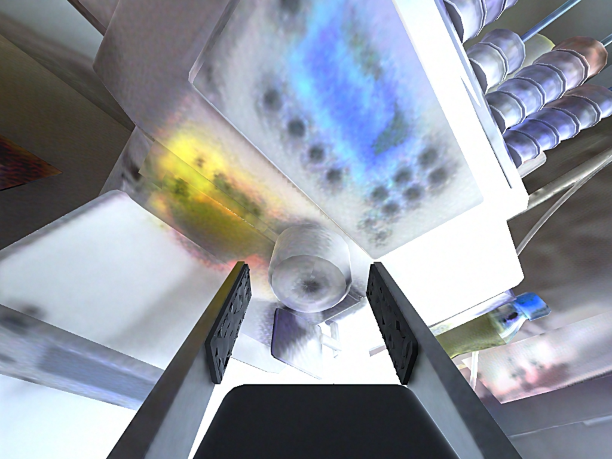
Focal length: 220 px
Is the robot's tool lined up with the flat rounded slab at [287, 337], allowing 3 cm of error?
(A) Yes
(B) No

(B) No

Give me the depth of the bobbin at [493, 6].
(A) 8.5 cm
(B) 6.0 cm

(A) 8.5 cm

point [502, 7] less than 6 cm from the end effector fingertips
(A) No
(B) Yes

(A) No

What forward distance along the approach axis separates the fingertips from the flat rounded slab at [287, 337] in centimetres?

0.9 cm

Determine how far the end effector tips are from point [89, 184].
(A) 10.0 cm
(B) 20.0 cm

(B) 20.0 cm

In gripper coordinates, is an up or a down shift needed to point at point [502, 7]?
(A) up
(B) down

(A) up

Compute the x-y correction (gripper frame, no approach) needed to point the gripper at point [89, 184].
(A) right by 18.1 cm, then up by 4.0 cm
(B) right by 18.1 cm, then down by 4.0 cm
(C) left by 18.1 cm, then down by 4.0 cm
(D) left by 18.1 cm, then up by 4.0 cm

(D) left by 18.1 cm, then up by 4.0 cm

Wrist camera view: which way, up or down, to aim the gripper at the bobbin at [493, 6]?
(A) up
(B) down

(A) up

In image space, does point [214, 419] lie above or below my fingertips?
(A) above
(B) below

(B) below

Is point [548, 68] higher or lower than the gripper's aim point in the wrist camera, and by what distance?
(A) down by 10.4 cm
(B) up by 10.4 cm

(B) up by 10.4 cm

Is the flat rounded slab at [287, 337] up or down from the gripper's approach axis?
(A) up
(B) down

(B) down

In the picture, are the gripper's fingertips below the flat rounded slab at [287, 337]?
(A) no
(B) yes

(A) no

